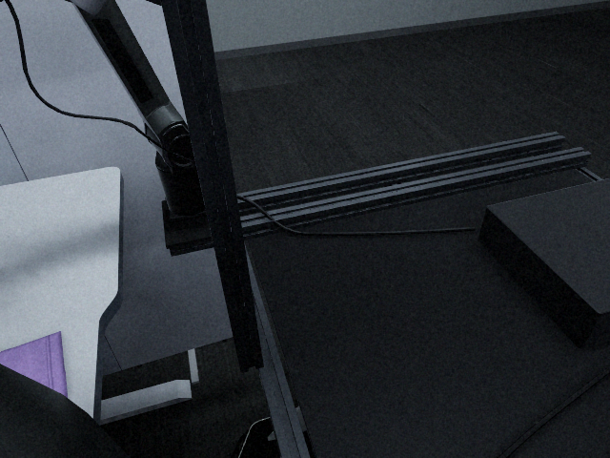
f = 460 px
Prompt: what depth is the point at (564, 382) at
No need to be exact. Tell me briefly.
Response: The point at (564, 382) sits 55 cm from the camera.

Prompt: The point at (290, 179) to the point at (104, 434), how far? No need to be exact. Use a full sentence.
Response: distance from the point at (290, 179) to the point at (104, 434) is roughly 215 cm

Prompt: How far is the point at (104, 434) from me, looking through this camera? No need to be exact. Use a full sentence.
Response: Along the camera's viewing axis, the point at (104, 434) is 10 cm out.

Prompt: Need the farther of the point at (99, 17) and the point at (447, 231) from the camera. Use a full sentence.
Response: Of the point at (99, 17) and the point at (447, 231), the one sitting further away is the point at (447, 231).

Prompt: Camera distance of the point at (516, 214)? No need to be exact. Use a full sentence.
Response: Judging by eye, the point at (516, 214) is 69 cm from the camera.

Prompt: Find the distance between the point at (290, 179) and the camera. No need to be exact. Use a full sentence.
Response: The camera sees the point at (290, 179) at a depth of 223 cm.

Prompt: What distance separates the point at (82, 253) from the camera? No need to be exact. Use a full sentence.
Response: The range from the camera to the point at (82, 253) is 76 cm.

